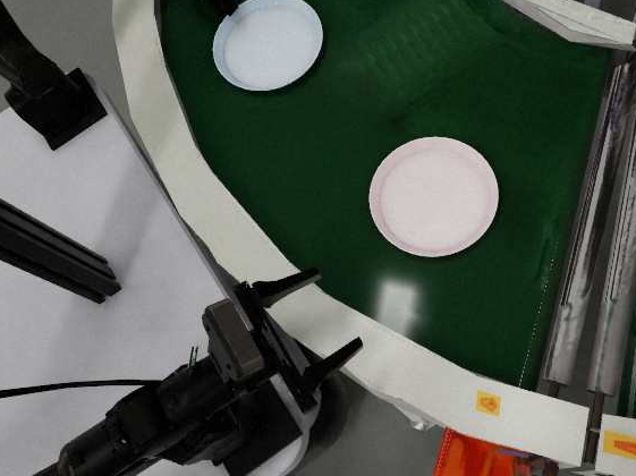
Operator: Can you tell how far the light blue plate near (x=252, y=60) is from the camera?
A) 114 cm
B) 72 cm
Robot: A)
Operator: How wide is the pale pink plate near (x=441, y=205)?
A) 18 cm
B) 37 cm
C) 26 cm
Robot: A)
Operator: I'd like the distance from the camera to the pale pink plate near (x=441, y=205).
A) 101 cm
B) 174 cm
C) 34 cm
D) 58 cm
Robot: A)
Operator: Any idea how far the pale pink plate near (x=441, y=205) is from the light blue plate near (x=252, y=60)?
A) 79 cm
B) 39 cm
C) 316 cm
D) 158 cm
Robot: B)
